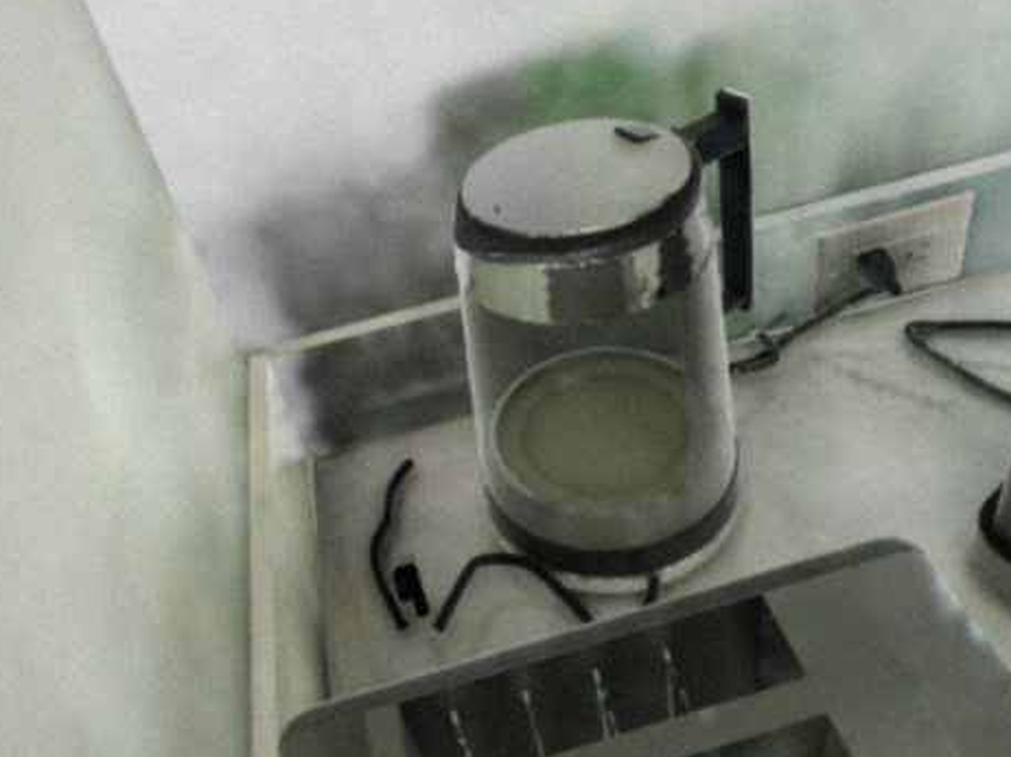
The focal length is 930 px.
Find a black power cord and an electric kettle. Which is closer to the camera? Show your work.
Black power cord: at (924, 322), depth ≈ 70.0 cm
Electric kettle: at (635, 381), depth ≈ 48.0 cm
Compare the depths: 48.0 < 70.0
Answer: electric kettle
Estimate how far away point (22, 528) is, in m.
0.28
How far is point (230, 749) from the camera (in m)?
0.42
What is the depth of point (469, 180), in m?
0.50
